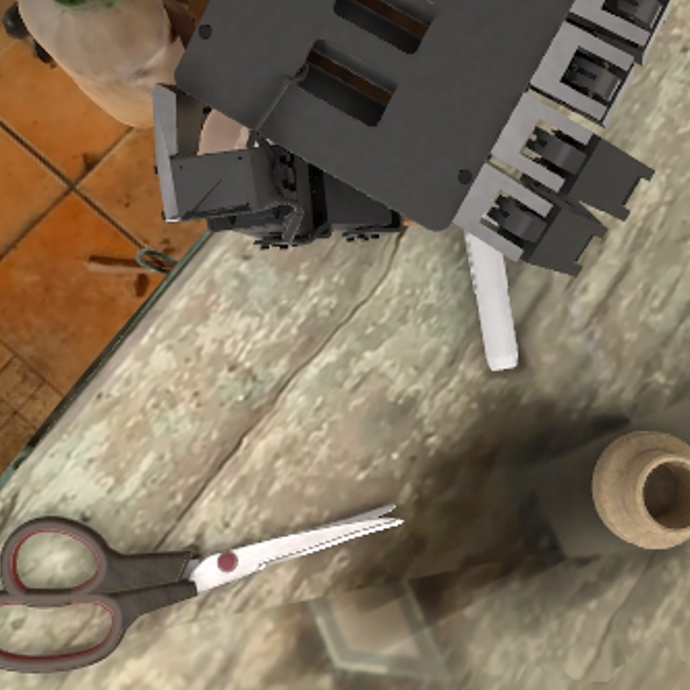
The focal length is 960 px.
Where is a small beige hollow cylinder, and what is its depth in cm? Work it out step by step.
Location: (633, 481)
Opposite edges: (652, 431), (652, 548)
Size in pixels = 548 - 431 = 117 px
Actual size ≈ 5.5 cm
Distance from the camera = focal length × actual size / size in pixels = 960 × 5.5 / 117 = 45.1 cm
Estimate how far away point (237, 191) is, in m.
0.348
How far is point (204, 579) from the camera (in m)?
0.450
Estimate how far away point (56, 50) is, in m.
1.006
